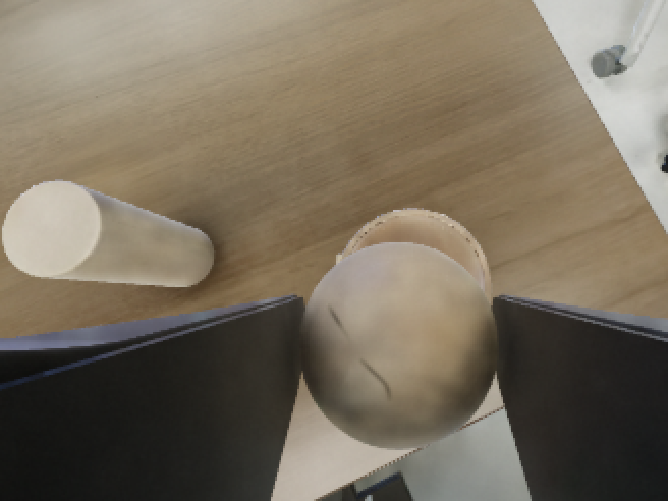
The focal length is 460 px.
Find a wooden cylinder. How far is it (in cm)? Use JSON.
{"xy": [92, 229], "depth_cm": 13.6}
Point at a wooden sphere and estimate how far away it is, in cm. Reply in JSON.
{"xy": [422, 381], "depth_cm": 7.6}
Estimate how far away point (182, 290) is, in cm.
22.1
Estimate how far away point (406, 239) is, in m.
0.156
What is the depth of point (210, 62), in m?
0.244
